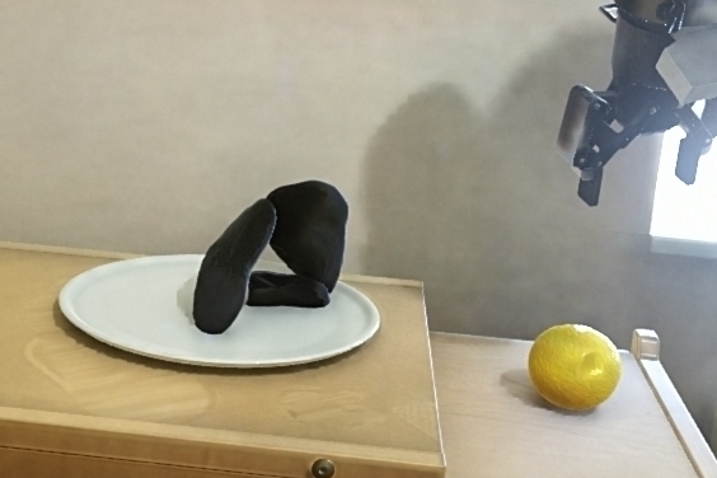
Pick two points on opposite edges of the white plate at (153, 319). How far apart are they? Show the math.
Physical size ≈ 26.3 cm
Opposite edges: (61, 290), (372, 334)
Size in pixels = √((372 - 61)² + (334 - 290)²) = 314 px
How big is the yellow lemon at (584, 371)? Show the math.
Physical size ≈ 7.1 cm
Opposite edges: (531, 345), (615, 387)
Size in pixels = √((615 - 531)² + (387 - 345)²) = 94 px
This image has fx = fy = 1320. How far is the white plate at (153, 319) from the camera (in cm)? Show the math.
Distance from the camera = focal length · physical size / size in pixels = 1320 · 26.3 / 314 = 110.6 cm
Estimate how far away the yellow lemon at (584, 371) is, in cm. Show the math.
Distance from the camera = focal length · physical size / size in pixels = 1320 · 7.1 / 94 = 99.7 cm
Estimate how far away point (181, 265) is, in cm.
121.7
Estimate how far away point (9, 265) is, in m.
1.214
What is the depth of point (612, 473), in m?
0.957
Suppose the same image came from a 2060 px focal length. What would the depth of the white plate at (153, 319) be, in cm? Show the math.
Distance from the camera = focal length · physical size / size in pixels = 2060 · 26.3 / 314 = 172.5 cm
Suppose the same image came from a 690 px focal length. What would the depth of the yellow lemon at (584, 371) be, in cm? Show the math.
Distance from the camera = focal length · physical size / size in pixels = 690 · 7.1 / 94 = 52.1 cm
